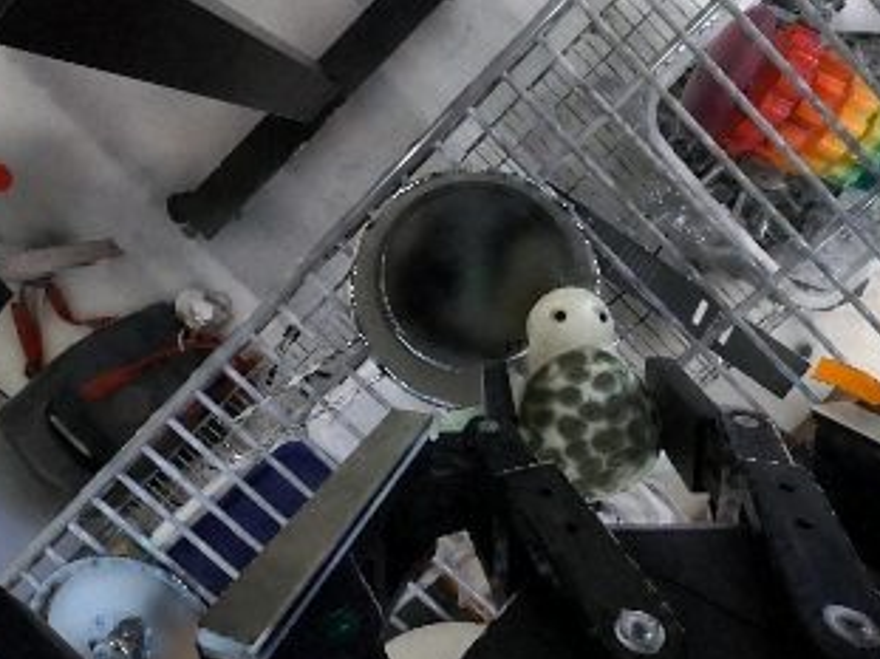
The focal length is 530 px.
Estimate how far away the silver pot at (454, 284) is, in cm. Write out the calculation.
True span ≈ 15.0 cm
Edges: (279, 441), (551, 195)
Apparent span = √((551 - 279)² + (441 - 195)²) = 367 px
Distance from the camera = focal length · true span / apparent span = 530 · 15.0 / 367 = 21.7 cm
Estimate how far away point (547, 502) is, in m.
0.088
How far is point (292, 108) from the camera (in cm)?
74.1
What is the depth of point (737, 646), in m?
0.069
